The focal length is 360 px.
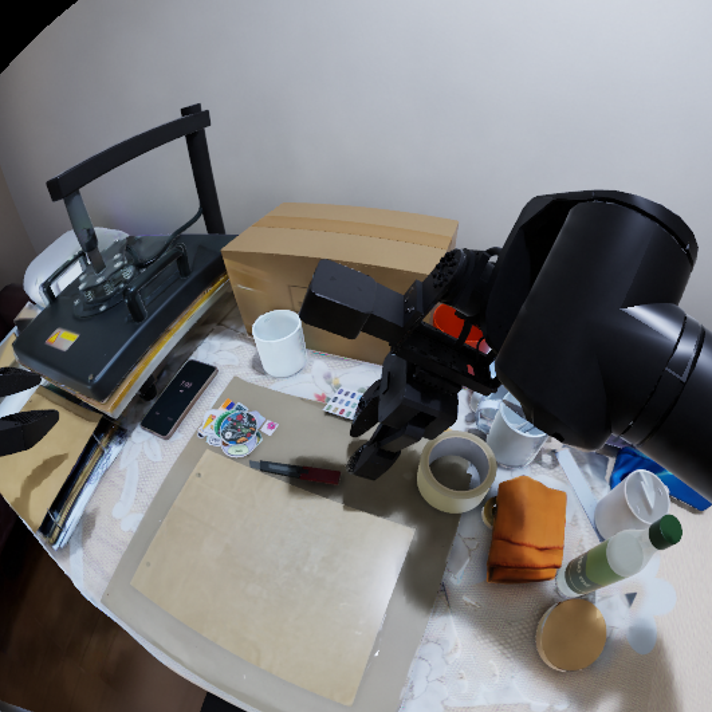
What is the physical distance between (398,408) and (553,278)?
0.546 ft

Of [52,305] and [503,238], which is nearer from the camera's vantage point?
[52,305]

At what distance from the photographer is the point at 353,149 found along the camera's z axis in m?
0.812

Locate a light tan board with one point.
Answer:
(239, 574)

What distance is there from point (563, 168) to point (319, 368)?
0.679 meters

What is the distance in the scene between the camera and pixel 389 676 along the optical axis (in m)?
0.274

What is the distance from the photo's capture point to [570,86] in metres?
0.514

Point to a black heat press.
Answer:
[121, 315]

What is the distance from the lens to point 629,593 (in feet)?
0.973

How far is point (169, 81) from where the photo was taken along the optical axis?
0.781m

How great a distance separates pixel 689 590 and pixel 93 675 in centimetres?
173.6

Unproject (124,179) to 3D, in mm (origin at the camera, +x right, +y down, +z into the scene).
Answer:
(-892, -706, 1093)

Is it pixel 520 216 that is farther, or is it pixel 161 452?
pixel 161 452

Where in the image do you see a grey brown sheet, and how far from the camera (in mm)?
(313, 436), 507 mm

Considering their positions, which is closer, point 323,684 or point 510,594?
point 323,684

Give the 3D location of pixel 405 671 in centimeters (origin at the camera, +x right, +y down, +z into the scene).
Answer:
(4.3, 33.3, 27.7)

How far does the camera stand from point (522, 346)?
6.17 inches

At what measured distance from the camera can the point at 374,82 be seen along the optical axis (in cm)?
67.3

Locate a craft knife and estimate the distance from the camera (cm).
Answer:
(286,471), 46.0 cm

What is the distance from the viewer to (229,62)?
0.714 m

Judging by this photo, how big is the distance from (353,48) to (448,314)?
66.7 centimetres

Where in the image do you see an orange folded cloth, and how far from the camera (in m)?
(537,557), 0.334 m
